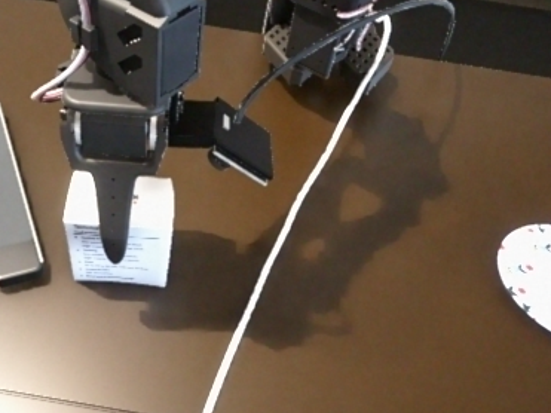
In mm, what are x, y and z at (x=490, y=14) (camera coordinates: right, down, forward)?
(341, -308, 1012)

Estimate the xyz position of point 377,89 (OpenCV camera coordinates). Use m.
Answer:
(0.088, -0.102, 0.534)

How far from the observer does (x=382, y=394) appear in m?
0.334

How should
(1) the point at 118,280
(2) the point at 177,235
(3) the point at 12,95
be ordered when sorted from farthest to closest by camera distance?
(3) the point at 12,95, (2) the point at 177,235, (1) the point at 118,280

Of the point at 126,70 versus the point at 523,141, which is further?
the point at 523,141

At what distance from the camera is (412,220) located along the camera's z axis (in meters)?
0.432

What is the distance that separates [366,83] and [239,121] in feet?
0.737

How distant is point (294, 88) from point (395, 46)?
23.56 inches

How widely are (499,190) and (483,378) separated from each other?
0.168 m

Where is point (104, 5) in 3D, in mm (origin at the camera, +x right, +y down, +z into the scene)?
(-68, -80, 228)

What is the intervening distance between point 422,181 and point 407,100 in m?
0.101

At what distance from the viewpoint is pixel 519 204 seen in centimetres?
46.4

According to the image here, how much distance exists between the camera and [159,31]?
22.1cm

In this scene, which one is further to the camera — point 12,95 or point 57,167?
point 12,95

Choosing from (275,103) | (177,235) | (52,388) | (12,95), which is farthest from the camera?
(275,103)

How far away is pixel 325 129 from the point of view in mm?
485

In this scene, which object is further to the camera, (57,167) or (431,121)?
(431,121)

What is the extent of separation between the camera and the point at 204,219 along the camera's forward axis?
15.62 inches

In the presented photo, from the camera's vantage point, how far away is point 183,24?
232mm

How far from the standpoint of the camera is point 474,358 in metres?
0.362

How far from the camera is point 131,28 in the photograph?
0.758 feet

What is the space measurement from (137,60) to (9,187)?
7.09 inches
